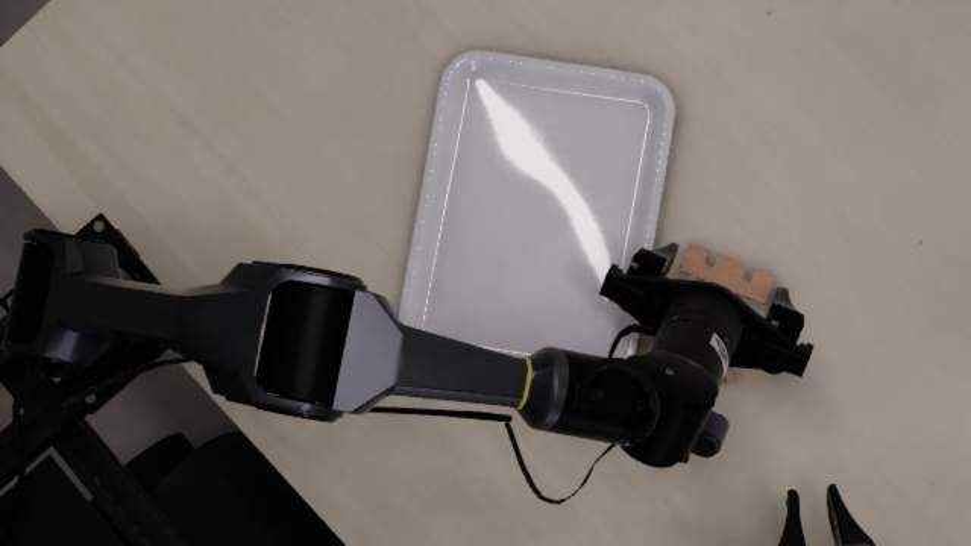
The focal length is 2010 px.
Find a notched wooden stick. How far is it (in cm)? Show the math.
Location: (760, 287)
Edge pixels: (684, 256), (770, 289)
Size in pixels = sqrt((770 - 684)^2 + (289 - 256)^2) = 92 px
Physical size: about 7.4 cm
Distance from the camera = focal length * physical size / size in pixels = 2010 * 7.4 / 92 = 161.7 cm
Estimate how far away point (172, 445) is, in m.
2.304
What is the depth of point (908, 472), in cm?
158.2
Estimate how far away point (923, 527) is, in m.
1.576
